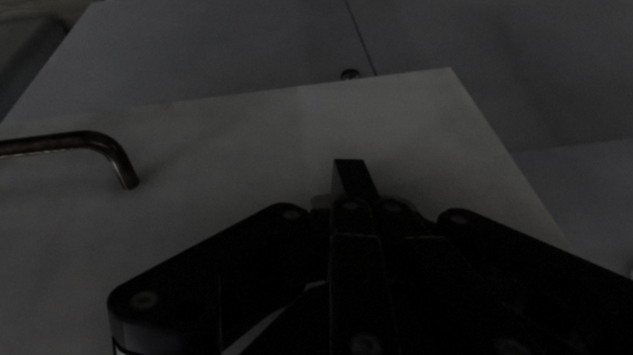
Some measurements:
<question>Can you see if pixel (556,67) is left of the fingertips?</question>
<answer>no</answer>
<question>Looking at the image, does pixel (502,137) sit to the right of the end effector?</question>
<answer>yes</answer>
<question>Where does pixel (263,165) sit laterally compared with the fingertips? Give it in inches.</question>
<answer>1.4 inches left</answer>
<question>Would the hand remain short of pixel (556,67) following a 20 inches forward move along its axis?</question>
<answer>no</answer>
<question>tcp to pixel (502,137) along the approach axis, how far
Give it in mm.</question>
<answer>201 millimeters</answer>
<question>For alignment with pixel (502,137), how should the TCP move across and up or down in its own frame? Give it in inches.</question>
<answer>6.8 inches right, 2.2 inches down</answer>
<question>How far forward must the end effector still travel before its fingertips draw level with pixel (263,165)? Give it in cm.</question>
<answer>2.9 centimeters</answer>
